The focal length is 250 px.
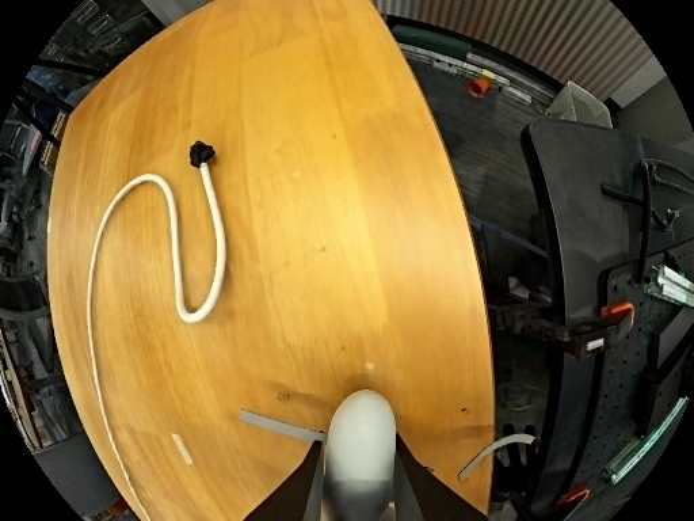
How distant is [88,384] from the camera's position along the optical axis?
0.634 feet

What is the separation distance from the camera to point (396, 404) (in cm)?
15.5

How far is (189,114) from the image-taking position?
18.6 cm

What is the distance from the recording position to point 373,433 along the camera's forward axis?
0.299 ft

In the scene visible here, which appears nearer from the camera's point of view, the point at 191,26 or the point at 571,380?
the point at 571,380

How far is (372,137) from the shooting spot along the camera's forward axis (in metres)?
0.165

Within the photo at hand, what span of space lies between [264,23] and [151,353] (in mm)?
360

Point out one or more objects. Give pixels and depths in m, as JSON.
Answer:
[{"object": "white rope", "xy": [201, 158], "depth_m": 0.161}, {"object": "hand controller", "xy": [368, 445], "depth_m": 0.089}]

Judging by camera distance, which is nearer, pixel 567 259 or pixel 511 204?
pixel 567 259

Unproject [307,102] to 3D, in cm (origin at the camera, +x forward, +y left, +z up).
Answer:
(17.2, 3.1, 12.4)

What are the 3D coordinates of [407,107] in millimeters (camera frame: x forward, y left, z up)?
(164, -45, 114)

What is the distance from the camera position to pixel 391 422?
0.098 metres

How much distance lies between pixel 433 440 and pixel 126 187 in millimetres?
358

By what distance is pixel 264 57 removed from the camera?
0.591 feet

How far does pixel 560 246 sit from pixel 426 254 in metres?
0.113

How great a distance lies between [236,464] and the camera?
166 millimetres

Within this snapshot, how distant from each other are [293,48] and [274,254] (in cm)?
19.5

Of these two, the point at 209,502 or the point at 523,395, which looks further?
the point at 523,395
